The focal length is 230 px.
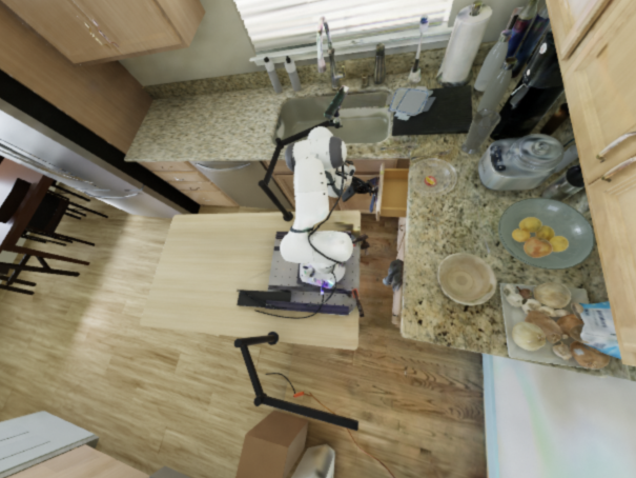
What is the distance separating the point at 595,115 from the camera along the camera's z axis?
53.8 cm

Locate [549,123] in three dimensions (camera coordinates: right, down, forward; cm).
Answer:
(105.1, -52.6, 106.2)

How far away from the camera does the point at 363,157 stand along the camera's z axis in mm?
1307

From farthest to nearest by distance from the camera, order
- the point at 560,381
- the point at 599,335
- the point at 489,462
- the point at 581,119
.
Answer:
the point at 489,462, the point at 560,381, the point at 599,335, the point at 581,119

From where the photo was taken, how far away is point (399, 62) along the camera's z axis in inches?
54.55

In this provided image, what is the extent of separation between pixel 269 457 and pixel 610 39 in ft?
6.917

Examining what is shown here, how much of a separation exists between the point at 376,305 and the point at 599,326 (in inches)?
49.04

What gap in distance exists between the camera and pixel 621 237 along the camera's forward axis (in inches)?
17.85

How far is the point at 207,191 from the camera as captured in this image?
2.170 metres

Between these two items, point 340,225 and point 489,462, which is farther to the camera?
point 489,462

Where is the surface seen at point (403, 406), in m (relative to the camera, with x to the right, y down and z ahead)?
(0.591, 1.176, 1.619)

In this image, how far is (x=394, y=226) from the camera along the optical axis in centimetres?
206.4

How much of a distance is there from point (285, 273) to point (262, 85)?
1.411 metres

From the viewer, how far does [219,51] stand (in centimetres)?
150.8

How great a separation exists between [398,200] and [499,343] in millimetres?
805

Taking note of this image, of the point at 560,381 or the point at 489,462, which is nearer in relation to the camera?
the point at 560,381

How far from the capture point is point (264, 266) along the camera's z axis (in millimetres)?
1245
